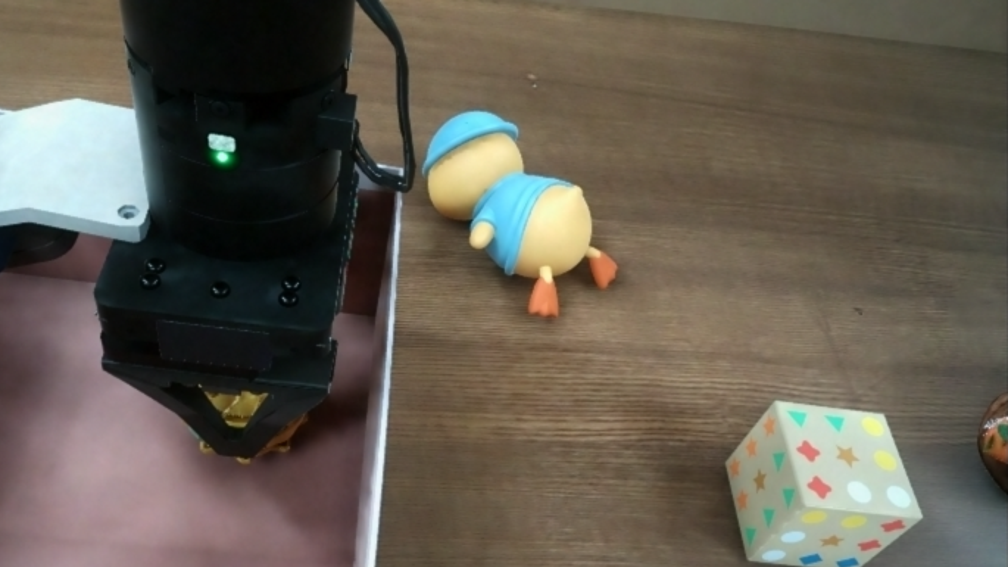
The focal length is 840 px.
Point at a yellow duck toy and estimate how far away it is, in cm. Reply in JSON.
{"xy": [471, 145], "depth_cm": 43.2}
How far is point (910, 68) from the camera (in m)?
0.660
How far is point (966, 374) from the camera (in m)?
0.449
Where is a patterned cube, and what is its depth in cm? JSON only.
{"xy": [849, 480], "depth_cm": 32.7}
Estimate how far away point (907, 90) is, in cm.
63.6
